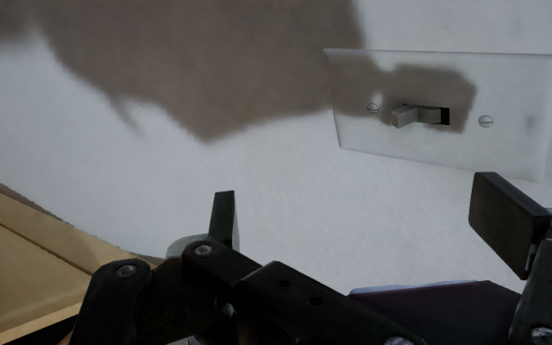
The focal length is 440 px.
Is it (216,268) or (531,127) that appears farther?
(531,127)

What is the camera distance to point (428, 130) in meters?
0.239

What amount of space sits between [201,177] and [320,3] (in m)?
0.225

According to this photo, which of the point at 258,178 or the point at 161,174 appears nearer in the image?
the point at 258,178

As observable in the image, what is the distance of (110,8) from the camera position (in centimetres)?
33.7

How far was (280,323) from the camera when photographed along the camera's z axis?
0.287 ft

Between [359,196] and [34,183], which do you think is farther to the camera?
[34,183]

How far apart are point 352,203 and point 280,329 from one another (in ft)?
0.737

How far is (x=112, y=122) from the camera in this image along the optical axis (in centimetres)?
45.0

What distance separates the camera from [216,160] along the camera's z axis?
1.263 ft

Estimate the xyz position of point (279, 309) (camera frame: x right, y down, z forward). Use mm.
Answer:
(1, 27, 86)

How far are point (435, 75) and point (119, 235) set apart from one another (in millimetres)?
557

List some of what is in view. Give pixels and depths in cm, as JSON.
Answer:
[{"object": "small grey lever", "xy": [404, 117], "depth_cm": 23.3}]

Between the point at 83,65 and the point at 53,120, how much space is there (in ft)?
0.501

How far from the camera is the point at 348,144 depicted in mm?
279

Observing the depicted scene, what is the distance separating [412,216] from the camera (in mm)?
292

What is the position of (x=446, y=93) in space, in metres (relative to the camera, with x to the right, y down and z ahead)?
(0.084, -0.039, 0.220)

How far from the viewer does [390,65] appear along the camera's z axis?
0.750 feet
